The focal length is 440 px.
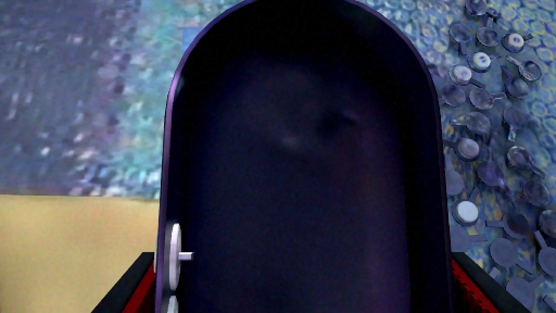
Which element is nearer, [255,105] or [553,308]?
[255,105]

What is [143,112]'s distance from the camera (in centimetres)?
24.4

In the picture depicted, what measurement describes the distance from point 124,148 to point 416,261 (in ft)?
0.54

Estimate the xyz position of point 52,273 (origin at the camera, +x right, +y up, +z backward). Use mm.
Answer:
(-103, -53, -200)

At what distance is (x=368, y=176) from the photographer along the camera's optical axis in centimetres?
14.5

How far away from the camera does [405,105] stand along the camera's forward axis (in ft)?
0.46

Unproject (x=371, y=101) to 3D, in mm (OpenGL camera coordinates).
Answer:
(32, 19, -151)

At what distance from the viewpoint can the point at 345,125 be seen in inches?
5.85

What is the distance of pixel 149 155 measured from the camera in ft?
0.77

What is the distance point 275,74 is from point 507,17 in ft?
0.76

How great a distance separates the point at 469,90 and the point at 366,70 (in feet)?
0.50

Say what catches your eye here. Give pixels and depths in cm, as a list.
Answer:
- push button [460, 210]: 23.8 cm
- round disc [538, 196]: 24.8 cm

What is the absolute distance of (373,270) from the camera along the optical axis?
139mm

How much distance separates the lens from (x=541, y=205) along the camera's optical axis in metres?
0.24

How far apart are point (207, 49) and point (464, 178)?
18.1 cm

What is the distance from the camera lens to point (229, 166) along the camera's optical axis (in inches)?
5.68

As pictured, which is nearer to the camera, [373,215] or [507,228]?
[373,215]

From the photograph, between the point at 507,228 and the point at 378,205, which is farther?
the point at 507,228
